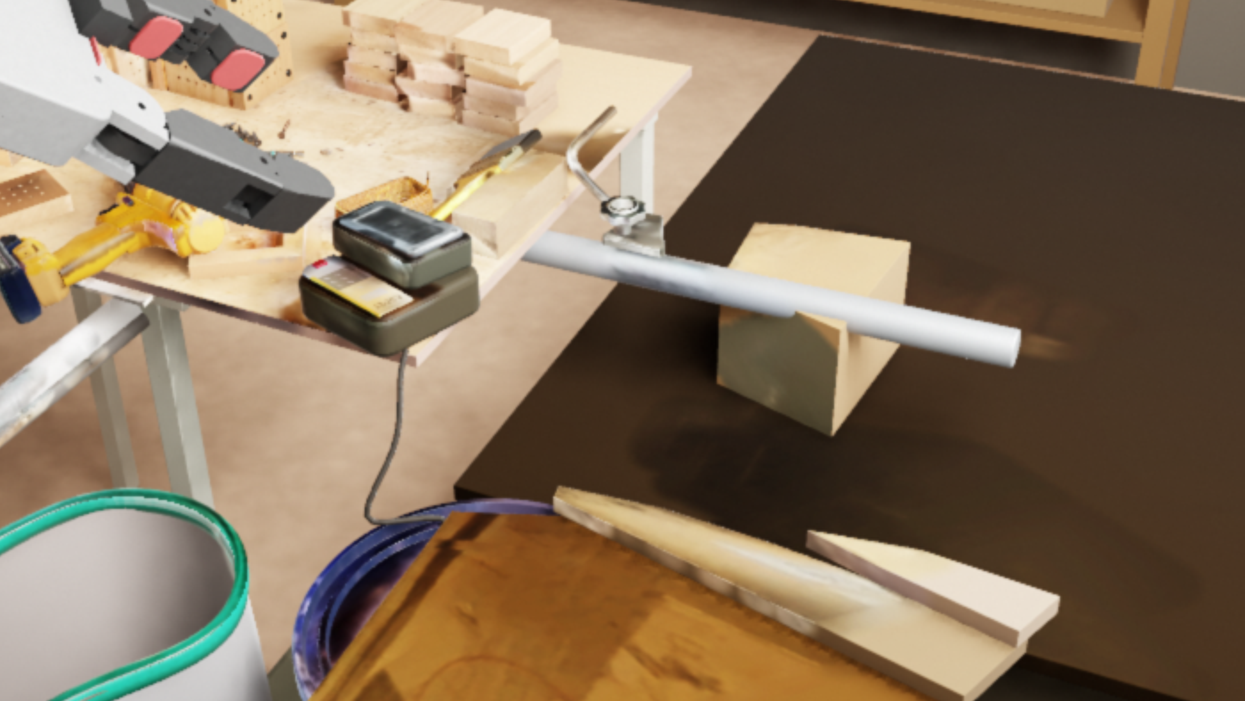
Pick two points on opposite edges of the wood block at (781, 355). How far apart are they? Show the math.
Real span ≈ 15.0 cm
Edges: (718, 329), (866, 390)
Apparent span = √((866 - 718)² + (390 - 329)²) = 160 px
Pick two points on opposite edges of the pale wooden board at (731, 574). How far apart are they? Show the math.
Real span ≈ 37.5 cm
Edges: (553, 506), (999, 677)
Apparent span = √((999 - 553)² + (677 - 506)²) = 478 px
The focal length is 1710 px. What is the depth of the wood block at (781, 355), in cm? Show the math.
Distance = focal length · real span / apparent span = 1710 · 15.0 / 160 = 160.3 cm
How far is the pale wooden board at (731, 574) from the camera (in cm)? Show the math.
Distance = focal length · real span / apparent span = 1710 · 37.5 / 478 = 134.2 cm
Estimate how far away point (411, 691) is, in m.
1.25
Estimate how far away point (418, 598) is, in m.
1.34
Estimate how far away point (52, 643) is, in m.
1.49
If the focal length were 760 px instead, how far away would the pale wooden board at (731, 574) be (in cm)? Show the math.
Distance = focal length · real span / apparent span = 760 · 37.5 / 478 = 59.6 cm
